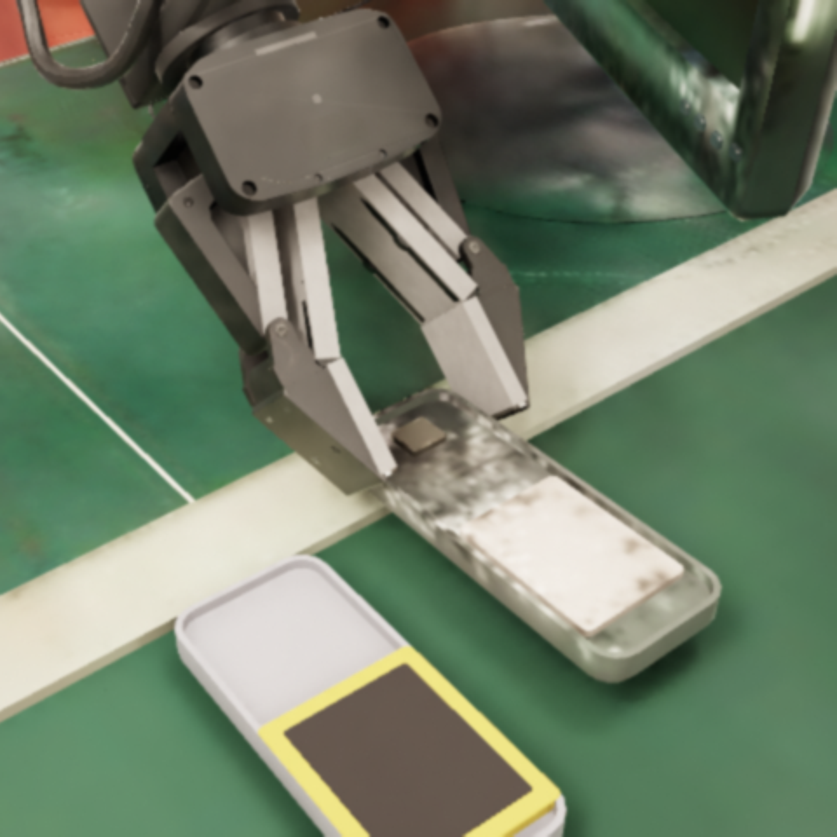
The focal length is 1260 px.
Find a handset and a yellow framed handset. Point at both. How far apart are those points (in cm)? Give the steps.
Handset: pixel (464, 483), depth ≈ 38.5 cm
Yellow framed handset: pixel (299, 626), depth ≈ 35.6 cm
Difference in the image plane ≈ 6.4 cm
Depth difference = 38.5 - 35.6 = 2.9 cm
Straight-line distance = √(difference in the image plane² + depth difference²) = √(6.4² + 2.9²) = 7.0 cm
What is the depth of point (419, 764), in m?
0.312
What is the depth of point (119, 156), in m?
0.624
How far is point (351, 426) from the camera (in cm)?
37.1
